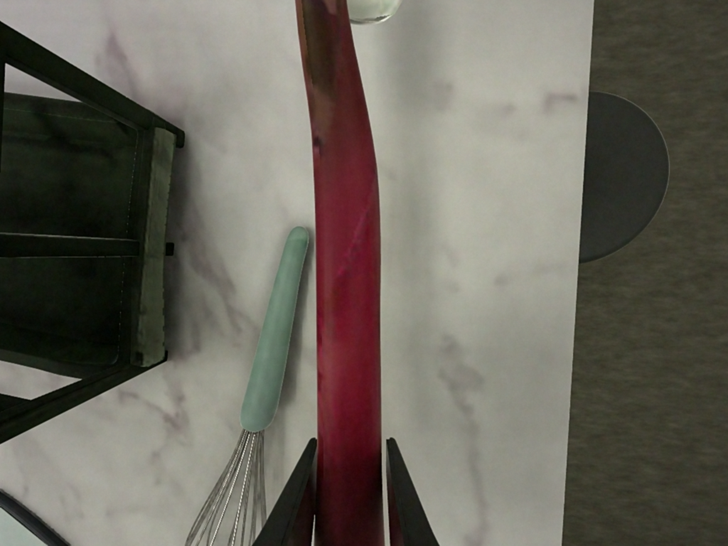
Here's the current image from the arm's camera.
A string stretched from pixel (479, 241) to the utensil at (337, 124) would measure 12cm.
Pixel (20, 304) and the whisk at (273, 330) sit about 21cm from each other.
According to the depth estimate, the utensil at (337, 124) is 6cm from the camera.
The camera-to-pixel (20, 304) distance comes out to 17cm.
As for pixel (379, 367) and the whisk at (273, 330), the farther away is the whisk at (273, 330).
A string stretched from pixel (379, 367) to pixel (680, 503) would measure 159cm.
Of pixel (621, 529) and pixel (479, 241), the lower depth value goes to pixel (479, 241).
